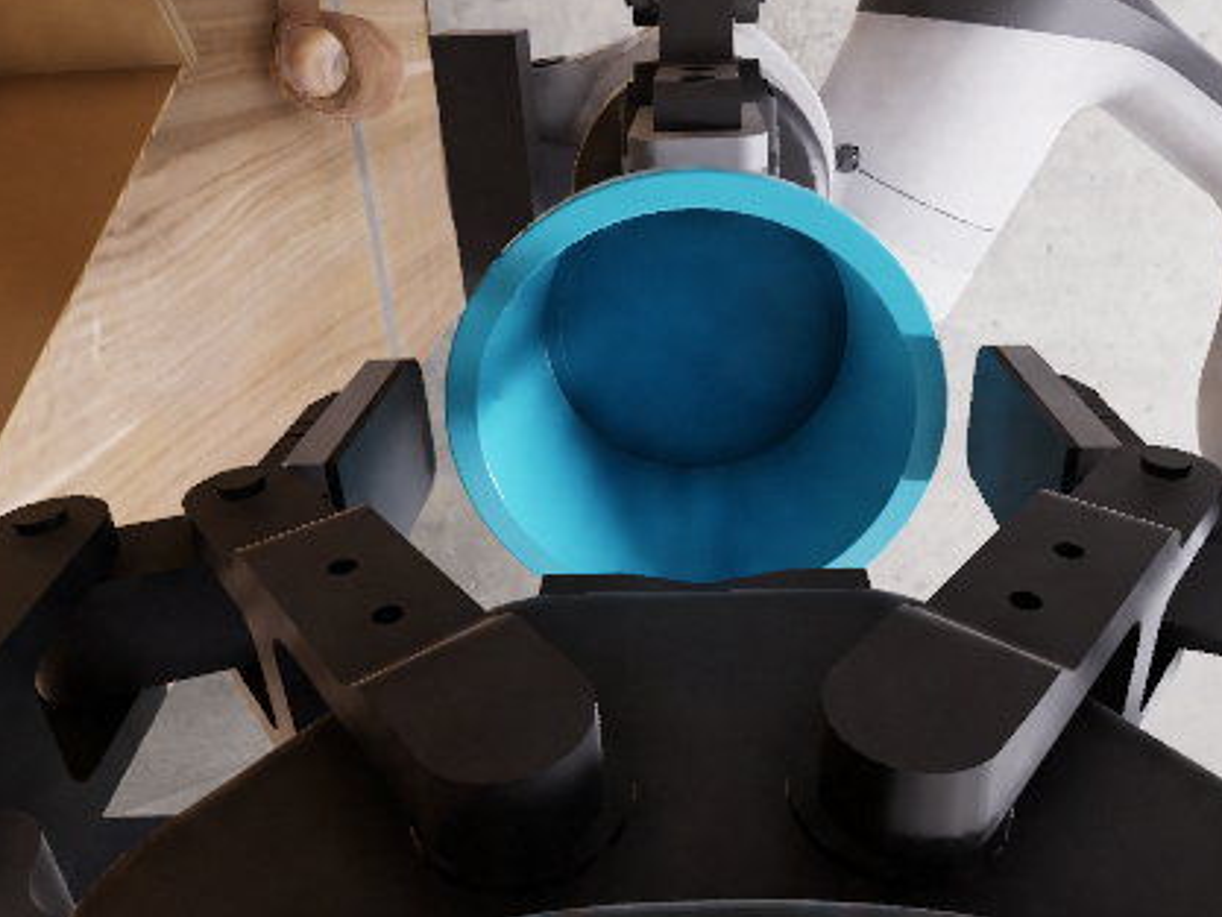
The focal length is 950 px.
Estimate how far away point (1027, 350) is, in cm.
13.8
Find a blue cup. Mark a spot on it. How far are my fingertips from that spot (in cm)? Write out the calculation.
Where the fingertips would meet: at (699, 393), depth ≈ 15.4 cm
Blue cup: at (649, 314), depth ≈ 17.5 cm
Ahead = object depth - fingertip depth = 17.5 - 15.4 = 2.1 cm
Right of the fingertips ≈ -0.9 cm
Down from the fingertips ≈ -1.5 cm
Total distance = √(ahead² + right² + down²) = √(2.1² + (-0.9)² + (-1.5)²) = 2.7 cm
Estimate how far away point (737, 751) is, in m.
0.068
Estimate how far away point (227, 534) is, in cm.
9.5
